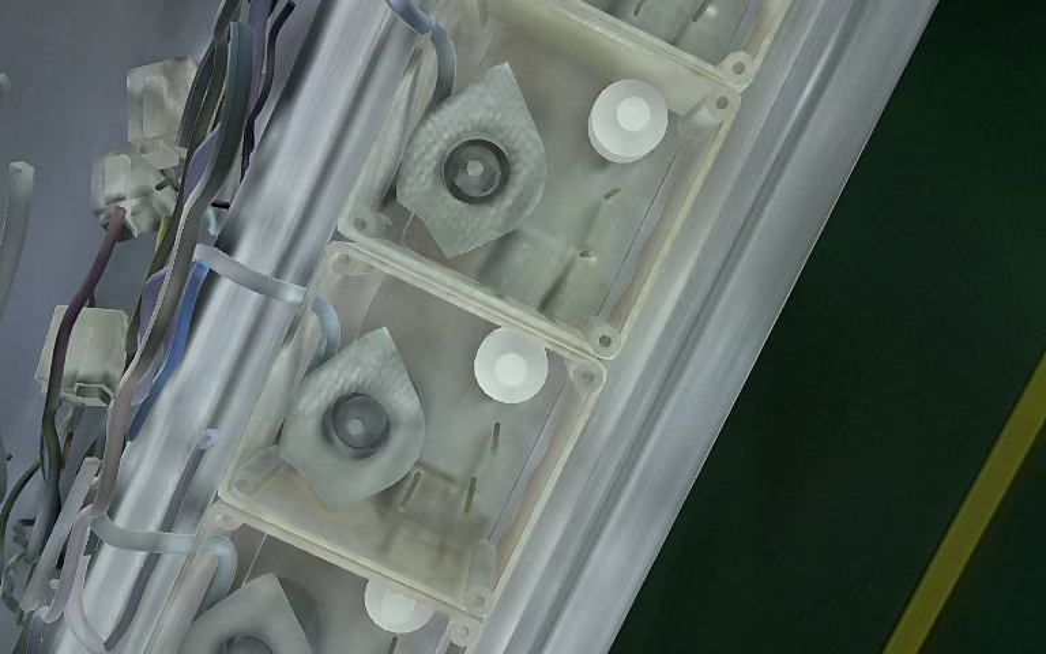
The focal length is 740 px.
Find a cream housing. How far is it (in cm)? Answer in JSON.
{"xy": [550, 109], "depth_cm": 14.5}
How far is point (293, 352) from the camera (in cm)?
13.0
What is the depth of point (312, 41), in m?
0.143
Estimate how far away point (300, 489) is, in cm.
14.3
